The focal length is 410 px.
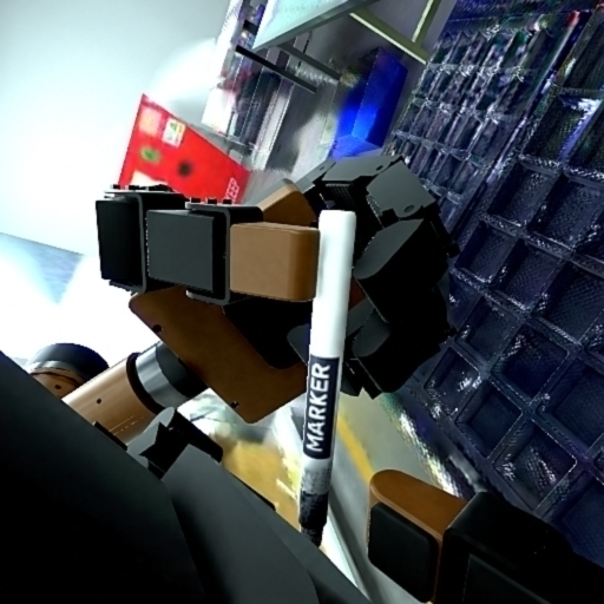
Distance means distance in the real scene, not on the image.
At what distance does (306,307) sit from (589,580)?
178 millimetres

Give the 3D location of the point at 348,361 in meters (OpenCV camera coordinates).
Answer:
(0.026, 0.033, 0.224)

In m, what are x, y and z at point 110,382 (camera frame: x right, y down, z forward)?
(-0.122, 0.051, 0.258)

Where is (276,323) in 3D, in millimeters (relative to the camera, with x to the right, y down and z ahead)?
(-16, 13, 251)

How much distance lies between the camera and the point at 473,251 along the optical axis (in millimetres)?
537

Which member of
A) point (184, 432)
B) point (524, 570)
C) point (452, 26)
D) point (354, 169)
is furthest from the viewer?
point (452, 26)

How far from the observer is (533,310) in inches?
17.16

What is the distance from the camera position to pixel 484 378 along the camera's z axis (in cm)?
46.8

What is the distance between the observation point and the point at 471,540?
0.338ft

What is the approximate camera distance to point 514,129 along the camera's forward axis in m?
0.535

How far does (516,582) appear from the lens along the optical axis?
0.096m

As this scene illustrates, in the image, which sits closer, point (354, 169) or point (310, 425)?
point (310, 425)

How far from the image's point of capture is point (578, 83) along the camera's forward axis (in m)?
0.464

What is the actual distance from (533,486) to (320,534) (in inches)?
14.08

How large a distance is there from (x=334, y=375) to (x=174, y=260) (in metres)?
0.075

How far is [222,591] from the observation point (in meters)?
0.031

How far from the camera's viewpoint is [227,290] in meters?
0.147

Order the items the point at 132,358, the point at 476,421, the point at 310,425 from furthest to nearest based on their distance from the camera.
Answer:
the point at 476,421, the point at 132,358, the point at 310,425

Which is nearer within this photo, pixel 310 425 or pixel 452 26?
pixel 310 425

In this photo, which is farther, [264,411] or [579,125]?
[579,125]

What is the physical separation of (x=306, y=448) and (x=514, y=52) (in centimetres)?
65.8

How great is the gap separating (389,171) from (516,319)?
367mm

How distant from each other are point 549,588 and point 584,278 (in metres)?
0.409
